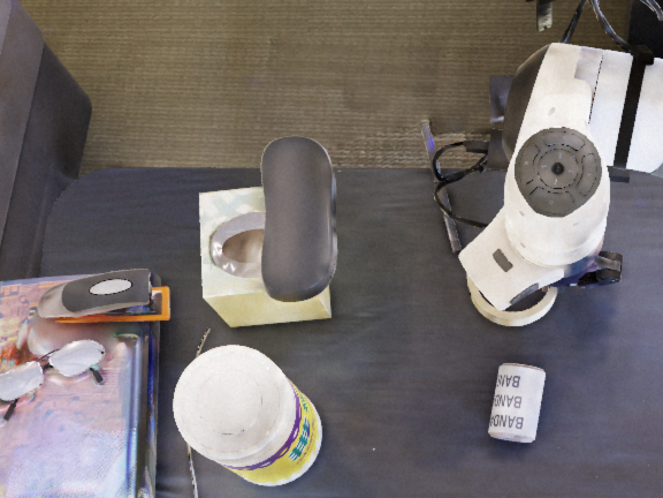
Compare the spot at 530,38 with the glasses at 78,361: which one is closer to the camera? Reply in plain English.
I'd say the glasses at 78,361.
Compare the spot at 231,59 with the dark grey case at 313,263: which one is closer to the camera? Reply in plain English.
I'd say the dark grey case at 313,263.
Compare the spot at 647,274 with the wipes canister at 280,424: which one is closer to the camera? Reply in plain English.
I'd say the wipes canister at 280,424.
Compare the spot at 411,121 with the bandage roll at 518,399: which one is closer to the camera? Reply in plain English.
I'd say the bandage roll at 518,399.
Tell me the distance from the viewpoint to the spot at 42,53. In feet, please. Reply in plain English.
It's about 7.0 ft away.
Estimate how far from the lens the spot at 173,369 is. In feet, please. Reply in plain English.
5.0 ft from the camera.
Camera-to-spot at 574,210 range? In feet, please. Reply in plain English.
Estimated at 3.7 ft.
